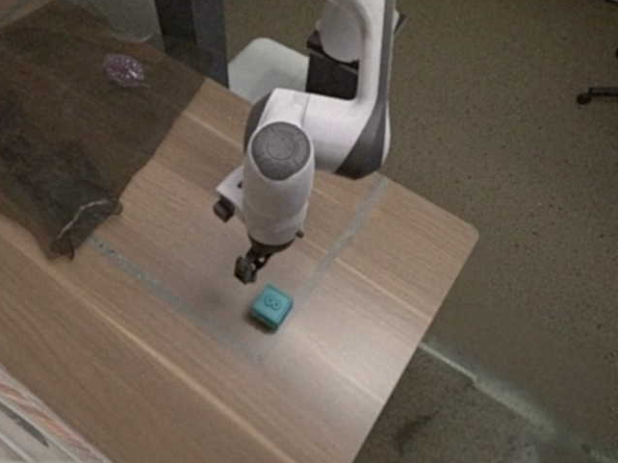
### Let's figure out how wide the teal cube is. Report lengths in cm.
6.1 centimeters

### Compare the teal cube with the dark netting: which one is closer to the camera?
the teal cube

